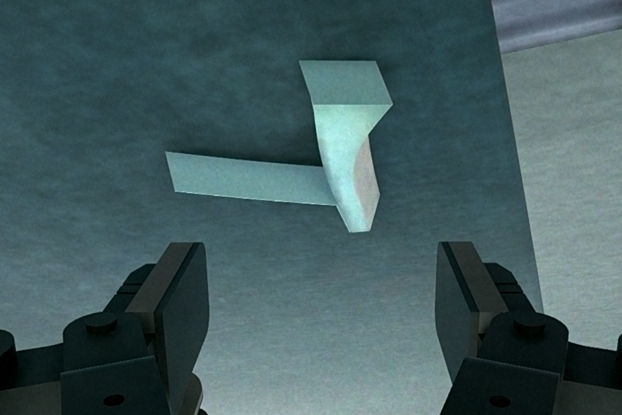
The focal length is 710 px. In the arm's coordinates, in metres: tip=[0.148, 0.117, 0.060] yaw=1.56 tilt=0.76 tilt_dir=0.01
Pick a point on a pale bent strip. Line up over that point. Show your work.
Pale bent strip: at (281, 180)
Spot straight below the gripper: (319, 48)
Offset right in the picture ≈ -0.014 m
Offset up in the picture ≈ -0.056 m
Picture right, in the arm's axes = (cos(yaw), sin(yaw)) = (cos(1.56), sin(1.56)) = (0.011, 1.000)
Picture up, in the arm's axes = (-sin(yaw), cos(yaw)) = (-1.000, 0.011)
Move = offset right * picture right + offset up * picture up = -0.014 * (0.011, 1.000) + (-0.056) * (-1.000, 0.011) = (0.056, -0.015) m
New position = tip + move = (0.148, 0.117) + (0.056, -0.015) = (0.204, 0.102) m
Length of the move = sqrt(0.056^2 + (-0.015)^2) = 0.058 m
Lined up to begin with (within 0.02 m)? 0.058 >= 0.02, so no
